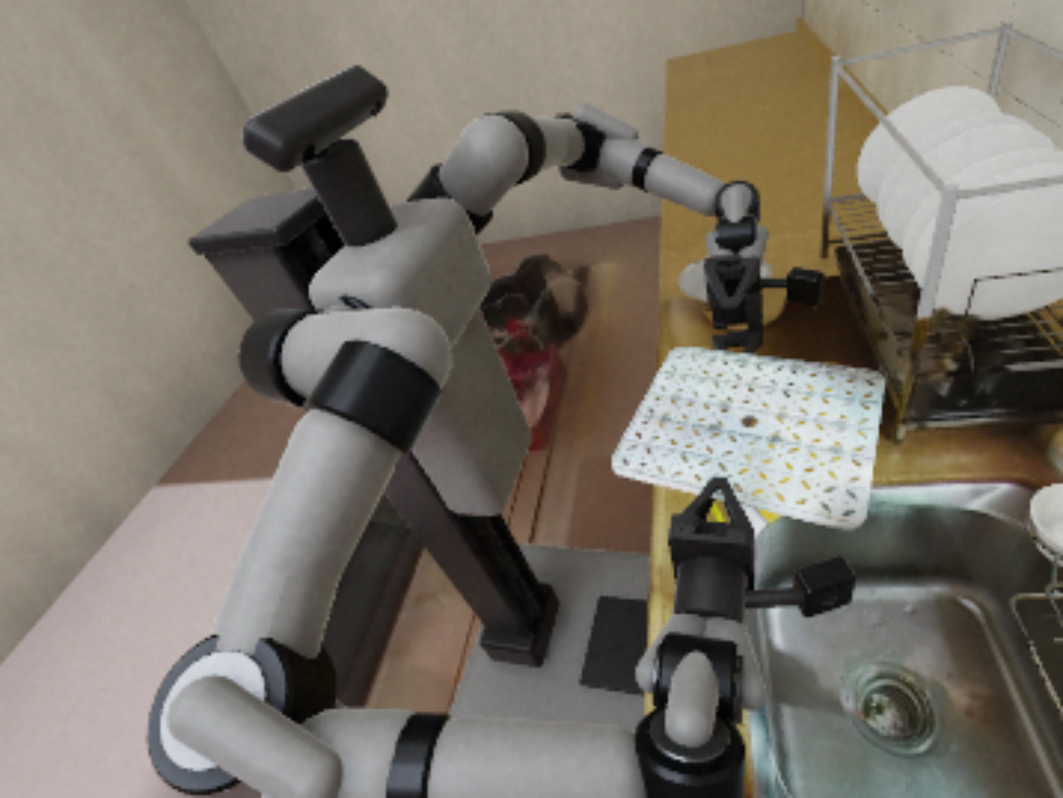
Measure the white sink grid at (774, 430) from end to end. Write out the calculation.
Actual size ≈ 24.4 cm
Edges: (641, 402), (875, 453)
Size in pixels = √((875 - 641)² + (453 - 402)²) = 239 px
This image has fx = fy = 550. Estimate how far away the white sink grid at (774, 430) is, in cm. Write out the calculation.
Depth = focal length · actual size / size in pixels = 550 · 24.4 / 239 = 56.2 cm
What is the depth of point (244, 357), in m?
0.511
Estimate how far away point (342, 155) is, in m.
0.524
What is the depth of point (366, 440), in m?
0.406
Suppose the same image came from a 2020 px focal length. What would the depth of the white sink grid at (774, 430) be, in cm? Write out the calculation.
Depth = focal length · actual size / size in pixels = 2020 · 24.4 / 239 = 206.2 cm
